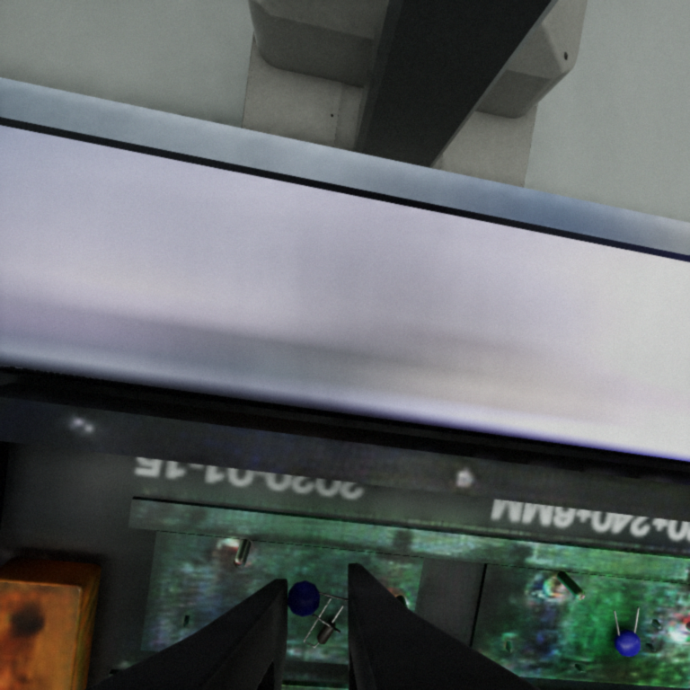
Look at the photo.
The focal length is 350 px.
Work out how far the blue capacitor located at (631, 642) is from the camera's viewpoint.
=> 9.3 cm
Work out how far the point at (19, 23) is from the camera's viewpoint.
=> 76.3 cm
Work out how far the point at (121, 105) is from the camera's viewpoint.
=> 23.3 cm
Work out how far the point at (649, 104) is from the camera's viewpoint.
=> 89.3 cm
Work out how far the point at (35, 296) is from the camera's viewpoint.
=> 7.5 cm
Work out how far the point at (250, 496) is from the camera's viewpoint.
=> 8.8 cm
